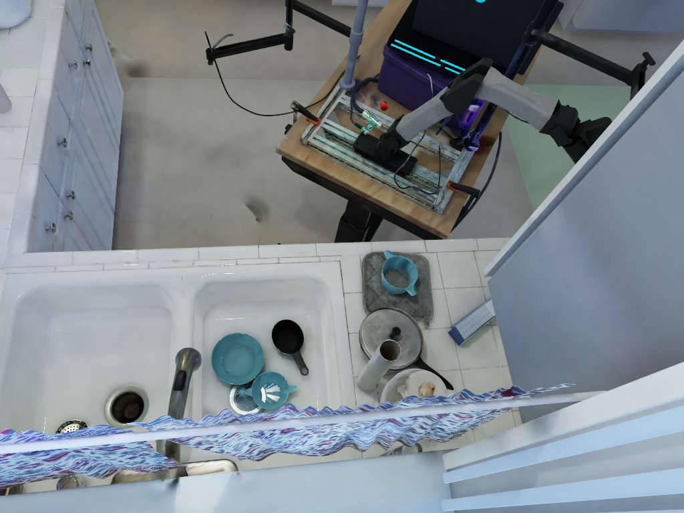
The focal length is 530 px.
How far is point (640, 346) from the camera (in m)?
0.57
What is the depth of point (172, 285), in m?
1.37
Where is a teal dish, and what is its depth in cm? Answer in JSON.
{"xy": [232, 357], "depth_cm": 149.1}
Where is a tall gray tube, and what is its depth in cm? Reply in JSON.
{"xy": [383, 363], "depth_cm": 107.5}
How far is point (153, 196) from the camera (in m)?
2.51
